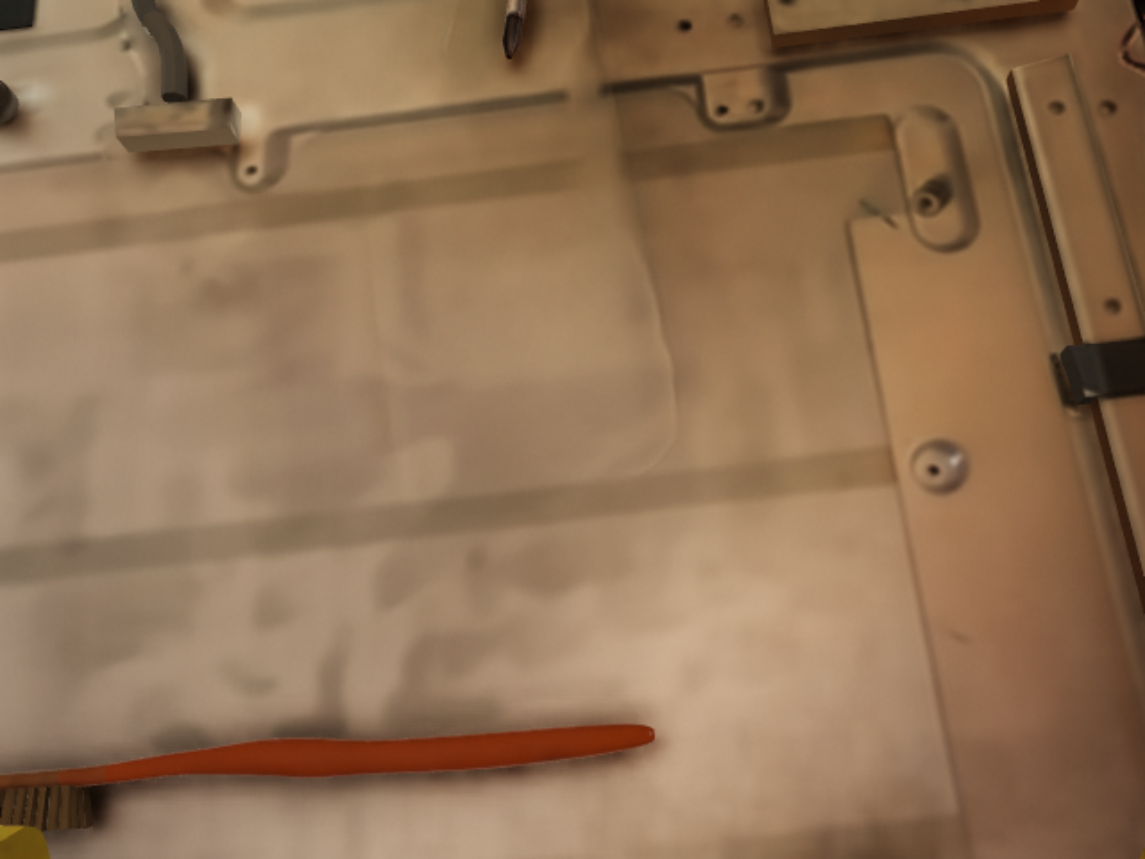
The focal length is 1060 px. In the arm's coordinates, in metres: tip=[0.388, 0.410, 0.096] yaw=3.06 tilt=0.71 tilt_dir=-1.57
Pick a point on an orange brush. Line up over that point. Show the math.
Orange brush: pixel (63, 802)
Where the gripper would land: (639, 822)
Error right in the image ~ -0.144 m
Error up in the image ~ 0.004 m
Image right, in the arm's axes = (cos(yaw), sin(yaw)) = (cos(3.06), sin(3.06)) = (-0.997, 0.082)
Image up, in the arm's axes = (-sin(yaw), cos(yaw)) = (-0.082, -0.997)
Move = error right * image right + error up * image up = -0.144 * (-0.997, 0.082) + 0.004 * (-0.082, -0.997) = (0.143, -0.016) m
Target = tip + move = (0.388, 0.410) + (0.143, -0.016) = (0.531, 0.394) m
Distance to move = sqrt(0.143**2 + (-0.016)**2) = 0.144 m
Lined up already (within 0.02 m)? 0.144 >= 0.02, so no
